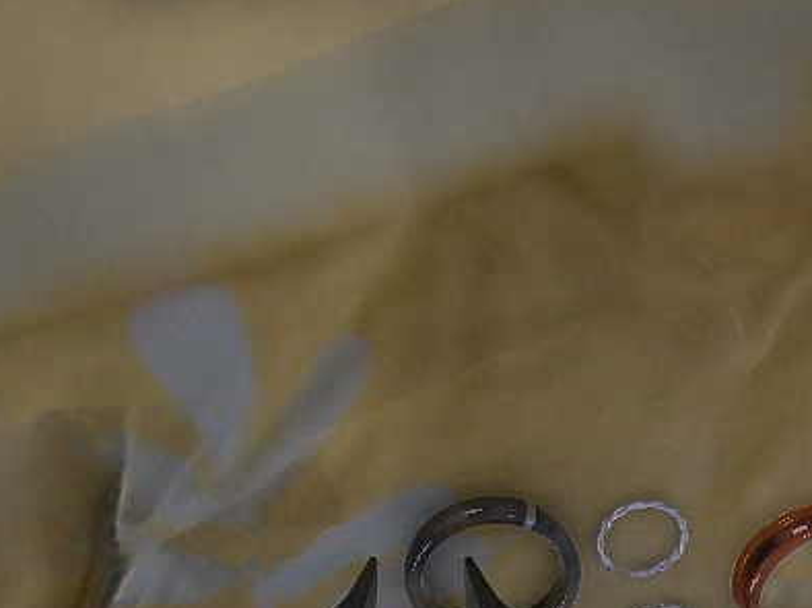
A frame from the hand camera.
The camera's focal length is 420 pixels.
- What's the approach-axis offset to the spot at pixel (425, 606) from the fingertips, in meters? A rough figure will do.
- 0.02 m
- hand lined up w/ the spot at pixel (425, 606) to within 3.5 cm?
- yes
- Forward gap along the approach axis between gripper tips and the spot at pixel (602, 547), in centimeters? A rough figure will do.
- 2 cm
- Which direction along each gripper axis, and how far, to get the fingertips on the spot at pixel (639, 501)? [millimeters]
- 92 mm right, 21 mm up, 14 mm forward
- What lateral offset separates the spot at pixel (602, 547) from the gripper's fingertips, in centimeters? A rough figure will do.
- 8 cm right
